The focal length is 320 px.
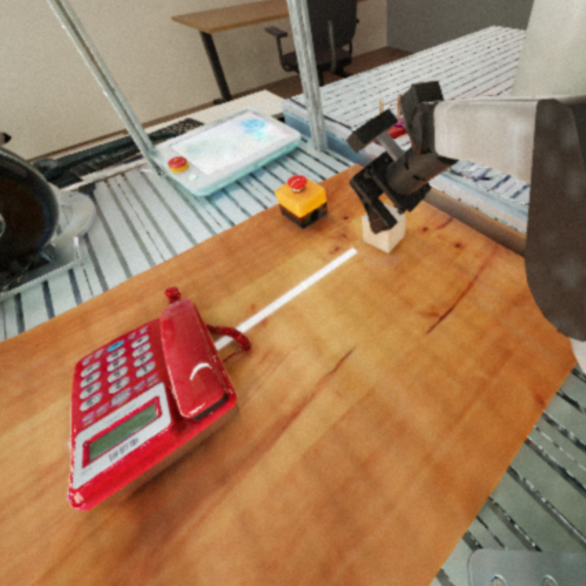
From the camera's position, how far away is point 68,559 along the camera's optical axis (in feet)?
1.479

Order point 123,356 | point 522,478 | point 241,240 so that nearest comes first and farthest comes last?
point 522,478
point 123,356
point 241,240

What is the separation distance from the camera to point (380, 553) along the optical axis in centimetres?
36.6

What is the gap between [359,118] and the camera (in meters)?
0.757

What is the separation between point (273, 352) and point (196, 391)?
0.126m

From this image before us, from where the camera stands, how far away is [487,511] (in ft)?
1.158

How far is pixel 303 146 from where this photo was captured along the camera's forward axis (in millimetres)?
859

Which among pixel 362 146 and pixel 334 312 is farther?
pixel 334 312

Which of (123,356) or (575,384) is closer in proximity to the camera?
(575,384)

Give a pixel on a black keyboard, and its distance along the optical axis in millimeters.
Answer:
(117,157), 947 millimeters

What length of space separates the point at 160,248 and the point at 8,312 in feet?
0.786

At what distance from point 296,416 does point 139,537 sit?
7.17 inches

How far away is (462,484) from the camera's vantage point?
0.369m

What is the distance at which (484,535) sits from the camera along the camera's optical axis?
0.345 metres

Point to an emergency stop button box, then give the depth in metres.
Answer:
[304,196], 0.617 metres

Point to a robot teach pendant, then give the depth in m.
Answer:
(220, 160), 0.798 m

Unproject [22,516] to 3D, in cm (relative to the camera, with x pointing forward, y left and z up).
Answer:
(48.8, 26.7, -21.7)

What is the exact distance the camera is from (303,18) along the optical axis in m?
0.580

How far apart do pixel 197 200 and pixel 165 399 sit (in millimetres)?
493

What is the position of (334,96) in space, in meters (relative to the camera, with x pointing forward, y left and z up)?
(0.879, -0.137, 0.618)
